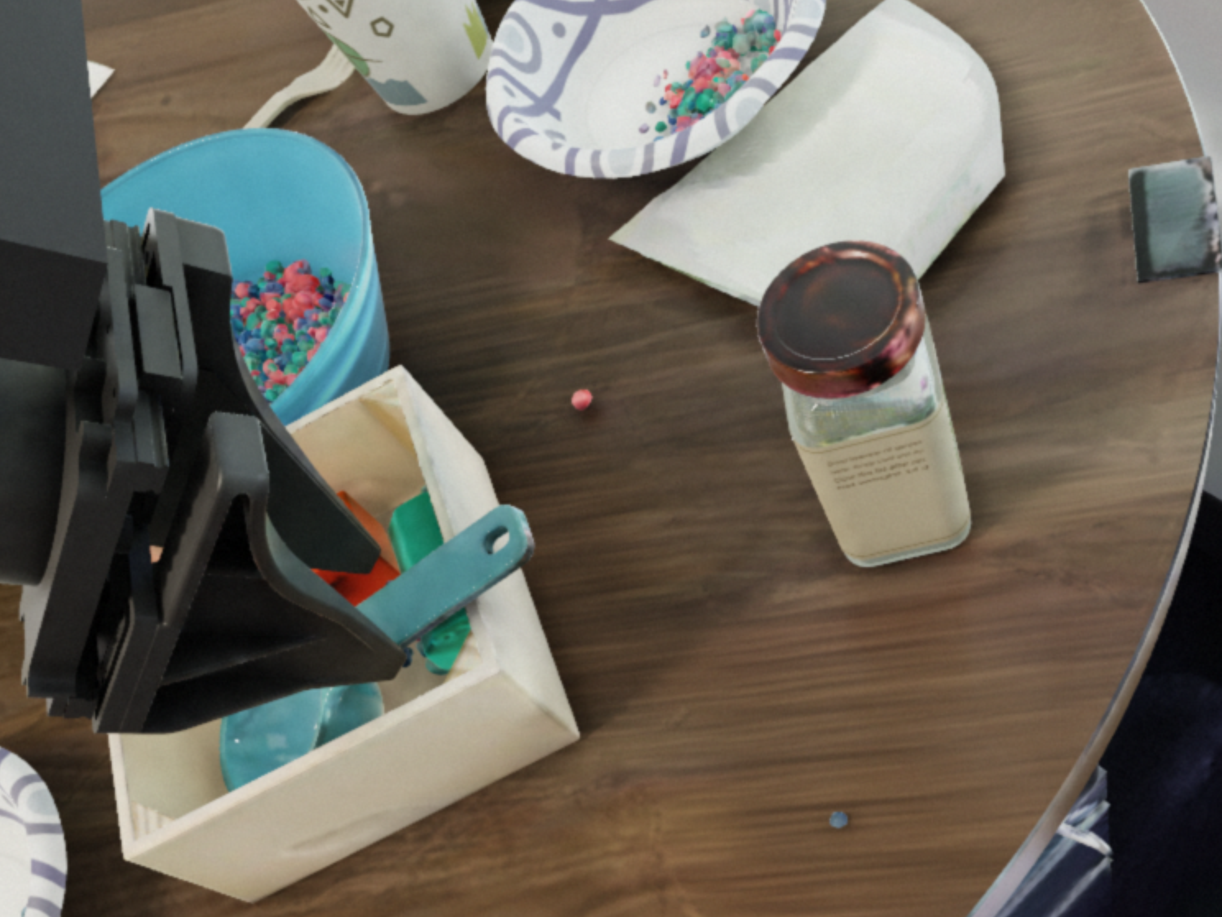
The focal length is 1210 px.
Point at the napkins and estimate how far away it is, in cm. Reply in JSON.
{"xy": [923, 145], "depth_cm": 45.1}
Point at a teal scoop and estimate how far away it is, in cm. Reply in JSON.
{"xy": [460, 584], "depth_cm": 36.4}
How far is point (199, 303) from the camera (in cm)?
29.5
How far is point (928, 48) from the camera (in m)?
0.484
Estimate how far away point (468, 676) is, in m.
0.356
